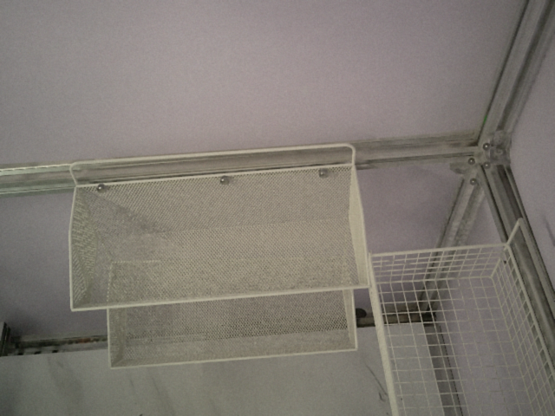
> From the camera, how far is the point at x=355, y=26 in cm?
57.9 cm
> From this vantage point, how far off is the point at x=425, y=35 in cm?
59.5 cm
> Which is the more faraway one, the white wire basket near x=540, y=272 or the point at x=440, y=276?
the point at x=440, y=276
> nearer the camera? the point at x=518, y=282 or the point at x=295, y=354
the point at x=518, y=282
